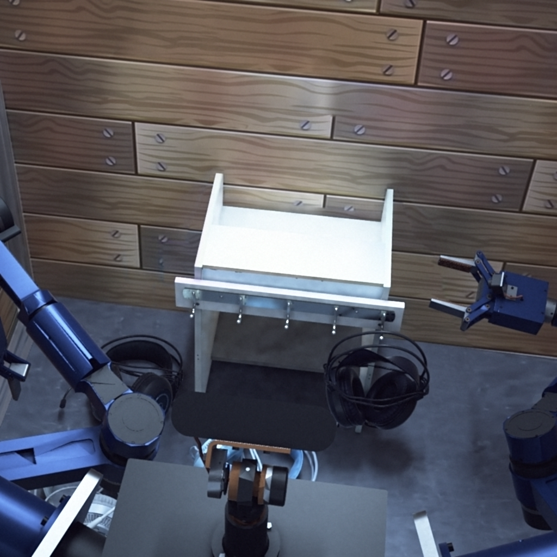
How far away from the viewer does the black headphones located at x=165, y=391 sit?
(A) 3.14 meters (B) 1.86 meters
(B) 1.86 meters
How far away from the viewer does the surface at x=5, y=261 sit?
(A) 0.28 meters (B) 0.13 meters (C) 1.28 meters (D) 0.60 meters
(C) 1.28 meters
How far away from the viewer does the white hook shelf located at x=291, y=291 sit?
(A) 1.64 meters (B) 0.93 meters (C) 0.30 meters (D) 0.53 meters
(A) 1.64 meters
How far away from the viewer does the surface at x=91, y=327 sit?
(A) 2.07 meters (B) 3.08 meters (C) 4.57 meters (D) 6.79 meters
(A) 2.07 meters
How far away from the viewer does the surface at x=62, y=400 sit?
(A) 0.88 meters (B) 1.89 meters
(B) 1.89 meters
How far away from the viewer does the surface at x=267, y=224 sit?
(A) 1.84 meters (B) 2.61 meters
(A) 1.84 meters
